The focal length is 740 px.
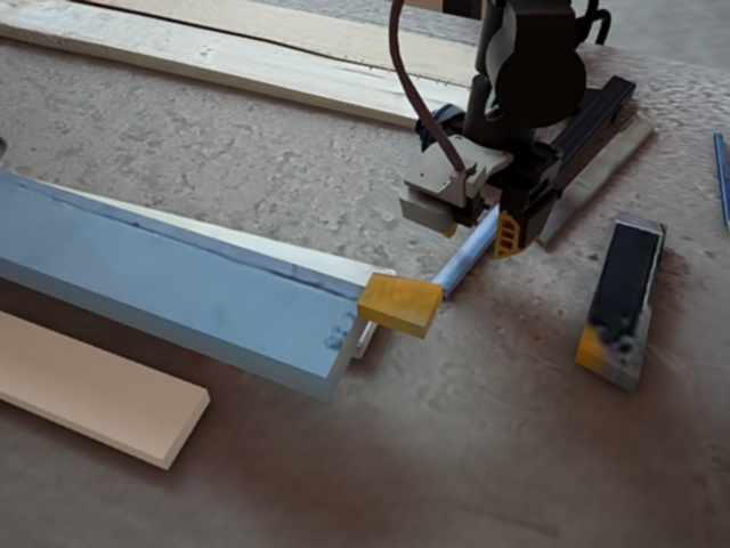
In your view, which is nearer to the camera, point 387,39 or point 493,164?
point 493,164

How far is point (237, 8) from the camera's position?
3.142ft

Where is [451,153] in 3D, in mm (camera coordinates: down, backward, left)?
(-81, -498, -58)

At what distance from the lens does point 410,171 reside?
54.6cm

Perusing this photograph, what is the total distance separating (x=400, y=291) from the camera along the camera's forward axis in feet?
1.701

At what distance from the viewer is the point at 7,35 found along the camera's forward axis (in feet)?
3.172

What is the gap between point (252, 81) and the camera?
0.847m

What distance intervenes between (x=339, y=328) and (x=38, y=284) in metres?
0.248

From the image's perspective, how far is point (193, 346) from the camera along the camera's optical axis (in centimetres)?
53.7

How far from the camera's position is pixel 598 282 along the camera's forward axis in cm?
61.1

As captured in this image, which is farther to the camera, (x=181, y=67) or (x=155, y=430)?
(x=181, y=67)

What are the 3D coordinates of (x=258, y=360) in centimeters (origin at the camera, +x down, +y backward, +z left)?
(5.9, -50.9, 7.3)

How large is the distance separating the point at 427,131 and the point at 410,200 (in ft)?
0.658

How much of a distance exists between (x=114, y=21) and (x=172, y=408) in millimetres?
606

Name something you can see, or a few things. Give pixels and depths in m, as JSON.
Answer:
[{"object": "blue pencil", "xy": [720, 162], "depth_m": 0.723}, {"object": "blue-grey rail", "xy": [162, 279], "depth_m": 0.552}, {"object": "pale wooden board", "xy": [391, 104], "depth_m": 0.805}, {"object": "offcut", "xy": [603, 167], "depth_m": 0.726}]

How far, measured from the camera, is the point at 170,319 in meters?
0.525

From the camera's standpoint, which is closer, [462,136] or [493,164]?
[493,164]

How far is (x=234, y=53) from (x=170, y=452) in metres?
0.527
